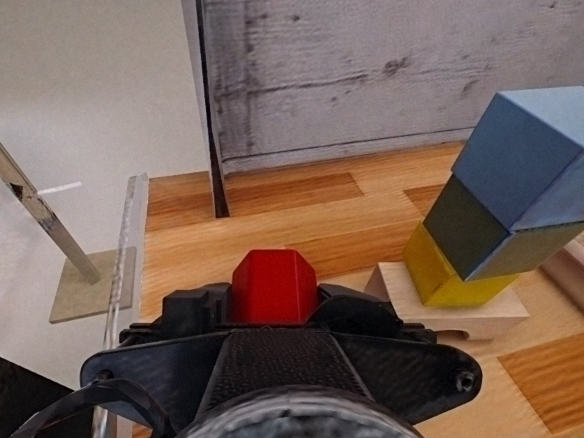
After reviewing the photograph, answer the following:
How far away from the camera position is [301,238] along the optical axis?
19.7 centimetres

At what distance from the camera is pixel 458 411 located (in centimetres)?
14.1

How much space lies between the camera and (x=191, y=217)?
0.201 meters

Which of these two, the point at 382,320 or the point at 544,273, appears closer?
the point at 382,320

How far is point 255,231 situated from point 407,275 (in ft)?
0.315

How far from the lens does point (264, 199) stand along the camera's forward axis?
0.719ft

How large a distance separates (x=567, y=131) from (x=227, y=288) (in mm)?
117

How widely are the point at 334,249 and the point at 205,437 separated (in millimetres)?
168

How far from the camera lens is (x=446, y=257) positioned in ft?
0.400

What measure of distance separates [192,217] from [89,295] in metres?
0.673

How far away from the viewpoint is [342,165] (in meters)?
0.253

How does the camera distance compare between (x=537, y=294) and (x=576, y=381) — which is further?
(x=537, y=294)

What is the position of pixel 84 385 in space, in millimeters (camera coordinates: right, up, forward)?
(-53, -42, 72)

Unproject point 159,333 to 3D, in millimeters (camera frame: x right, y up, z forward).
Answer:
(-42, -36, 90)

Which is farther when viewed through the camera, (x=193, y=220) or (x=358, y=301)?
(x=193, y=220)

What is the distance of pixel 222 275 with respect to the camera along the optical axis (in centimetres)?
17.4

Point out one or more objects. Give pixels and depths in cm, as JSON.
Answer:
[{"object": "blue cube", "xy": [527, 141], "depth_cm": 8.4}, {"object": "green cube", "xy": [473, 233], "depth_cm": 10.7}]

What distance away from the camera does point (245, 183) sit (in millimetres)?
229
